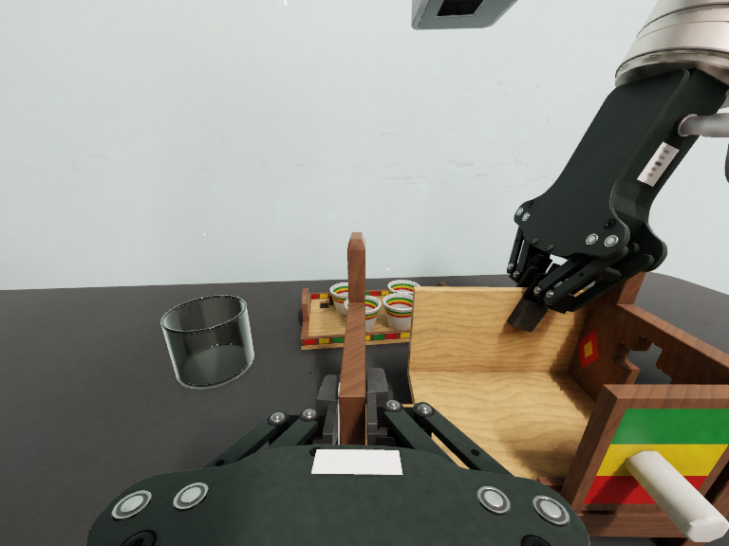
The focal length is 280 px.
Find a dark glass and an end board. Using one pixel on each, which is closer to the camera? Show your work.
Dark glass: pixel (218, 351), depth ≈ 22.4 cm
End board: pixel (356, 323), depth ≈ 14.5 cm
Comparison: 14.5 < 22.4
Answer: end board
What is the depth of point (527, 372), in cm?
20.6
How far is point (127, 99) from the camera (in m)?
0.359
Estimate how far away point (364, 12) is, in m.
0.353
